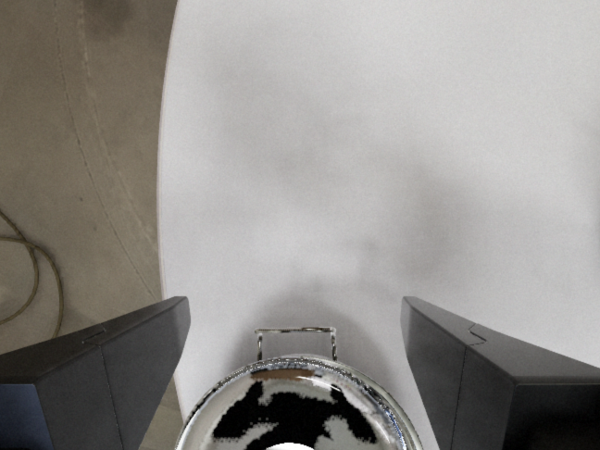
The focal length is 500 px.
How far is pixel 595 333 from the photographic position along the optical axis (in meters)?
0.23

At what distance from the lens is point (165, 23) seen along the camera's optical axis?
3.292 ft

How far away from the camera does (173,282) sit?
23.7 cm

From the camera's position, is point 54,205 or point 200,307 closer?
point 200,307

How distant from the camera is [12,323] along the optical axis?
97.1 cm

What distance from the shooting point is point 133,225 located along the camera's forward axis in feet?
3.20

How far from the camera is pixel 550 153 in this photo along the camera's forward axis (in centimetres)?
23.5

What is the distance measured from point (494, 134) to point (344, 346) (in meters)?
0.12

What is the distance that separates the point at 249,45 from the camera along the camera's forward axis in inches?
9.59

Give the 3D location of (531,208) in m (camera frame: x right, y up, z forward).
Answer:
(0.109, 0.008, 0.233)

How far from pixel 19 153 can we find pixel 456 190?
0.99 meters

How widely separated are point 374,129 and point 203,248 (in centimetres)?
9.9

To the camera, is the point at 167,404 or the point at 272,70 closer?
the point at 272,70

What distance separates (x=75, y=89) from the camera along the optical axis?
1001 mm

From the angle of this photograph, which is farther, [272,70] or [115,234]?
[115,234]

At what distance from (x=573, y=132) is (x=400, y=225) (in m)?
0.09

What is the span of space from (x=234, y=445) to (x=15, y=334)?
0.95m

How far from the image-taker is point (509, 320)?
230 mm

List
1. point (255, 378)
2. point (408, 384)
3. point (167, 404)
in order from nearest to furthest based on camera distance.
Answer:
point (255, 378)
point (408, 384)
point (167, 404)

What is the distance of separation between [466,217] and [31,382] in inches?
7.66

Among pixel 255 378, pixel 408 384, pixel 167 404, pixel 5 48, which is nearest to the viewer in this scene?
pixel 255 378

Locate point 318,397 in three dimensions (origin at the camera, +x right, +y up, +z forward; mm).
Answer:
(7, -65, 187)

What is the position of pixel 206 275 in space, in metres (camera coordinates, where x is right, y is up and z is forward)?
(-0.043, -0.024, 0.237)
